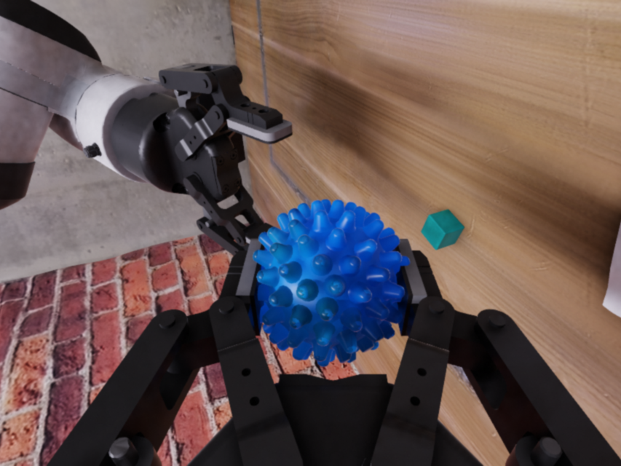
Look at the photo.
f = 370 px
Operator: i need the depth for the blue ball @ (349, 282)
(A) 129 mm (B) 71 mm (C) 236 mm (D) 430 mm
Robot: A
Operator: How far is the spot at pixel (49, 421) from me, looking through this camera?
(A) 687 mm (B) 323 mm (C) 471 mm
Robot: A
Operator: which one is more distant the spot at pixel (148, 116) or the spot at pixel (360, 292)
(A) the spot at pixel (148, 116) (B) the spot at pixel (360, 292)
Robot: A
Operator: Which has the larger depth value, the spot at pixel (572, 203) or the spot at pixel (207, 255)?
(A) the spot at pixel (572, 203) (B) the spot at pixel (207, 255)
Robot: B
Operator: How much is the distance from the blue ball @ (349, 282) to the spot at pixel (101, 111)?
(A) 273 mm (B) 1214 mm (C) 575 mm (D) 2561 mm
Robot: A
Operator: How far would I have to move to get from the spot at pixel (207, 255) to the spot at pixel (360, 292) in a straight line?
(A) 951 mm (B) 1550 mm
Robot: A
